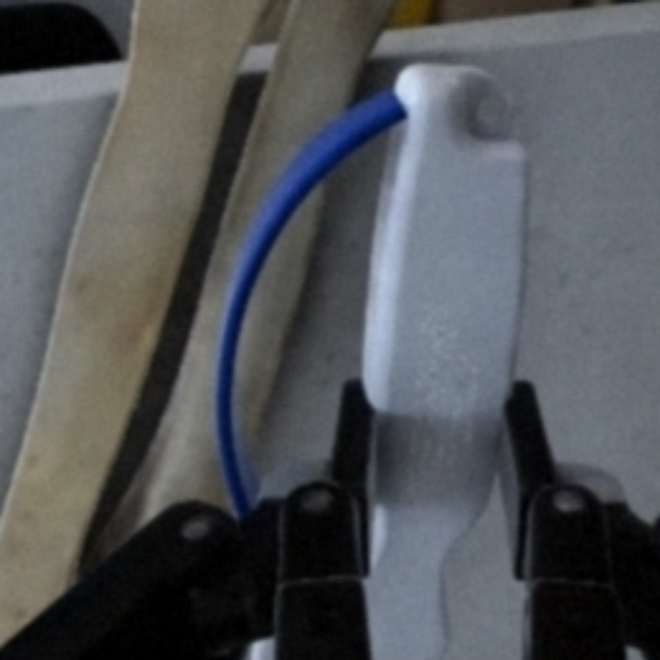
1. Is the point at 526,491 in front of the wooden utensils @ 135,176, as seen from the camera? Yes or no?
Yes
2. What's the depth of the white knife sharpener @ 425,425 in this frame? Tell me briefly.
Around 168 mm.
3. The point at 135,387 is how far from the camera? Answer in a sentence.
The depth is 214 mm.
4. which one closer to camera, the point at 453,580 or the point at 478,508? Answer in a sentence.
The point at 478,508 is nearer the lens.
5. Distance from the point at 135,387 to the white knife sharpener @ 425,425? Answer in a sentence.
They're about 82 mm apart.
6. Is the point at 442,359 more remote from the camera than the point at 290,404? Yes or no?
No
